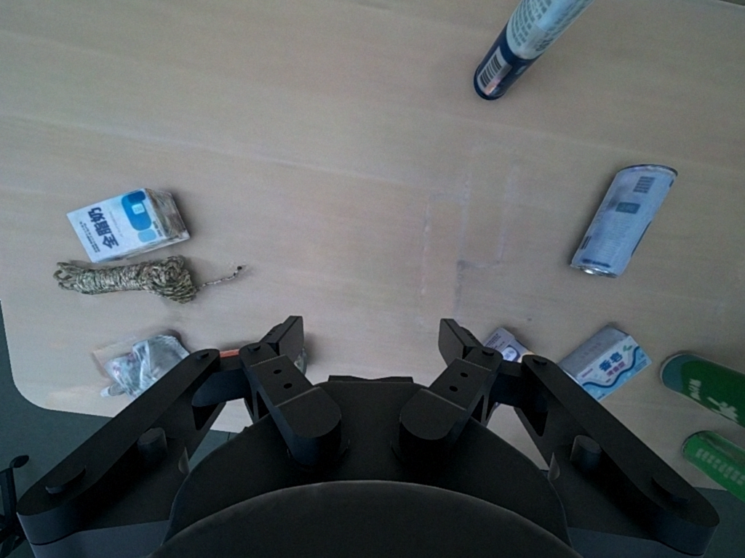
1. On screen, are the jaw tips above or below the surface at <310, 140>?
below
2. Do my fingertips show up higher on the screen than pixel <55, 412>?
yep
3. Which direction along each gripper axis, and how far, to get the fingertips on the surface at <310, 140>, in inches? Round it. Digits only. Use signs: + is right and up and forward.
(-3, +7, +8)
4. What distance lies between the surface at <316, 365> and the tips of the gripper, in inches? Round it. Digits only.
10
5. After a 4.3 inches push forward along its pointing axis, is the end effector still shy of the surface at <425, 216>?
yep
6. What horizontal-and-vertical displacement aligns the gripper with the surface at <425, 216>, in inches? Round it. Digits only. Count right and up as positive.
(+3, +3)
